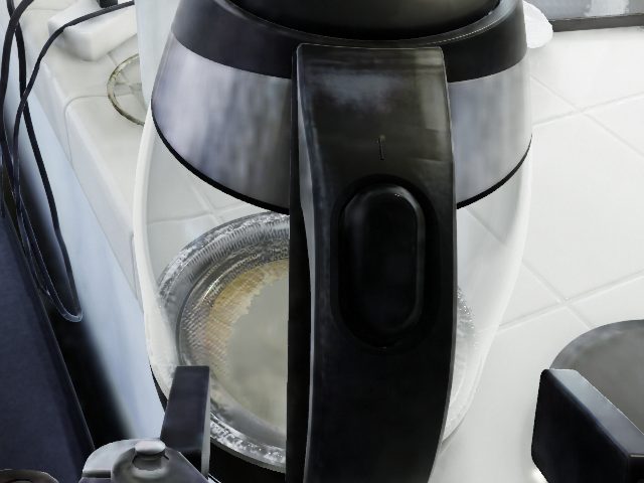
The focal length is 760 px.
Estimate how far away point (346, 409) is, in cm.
18.0
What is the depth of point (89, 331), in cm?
94.2
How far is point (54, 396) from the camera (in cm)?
76.5
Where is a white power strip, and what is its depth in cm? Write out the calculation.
Location: (109, 30)
Edge pixels: (91, 19), (103, 54)
Size in pixels = sqrt((103 - 91)**2 + (54 - 19)**2) = 37 px
Real size ~ 2.9 cm
Depth = focal length * real size / size in pixels = 760 * 2.9 / 37 = 59.6 cm
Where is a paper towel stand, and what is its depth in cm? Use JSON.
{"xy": [109, 88], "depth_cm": 58.0}
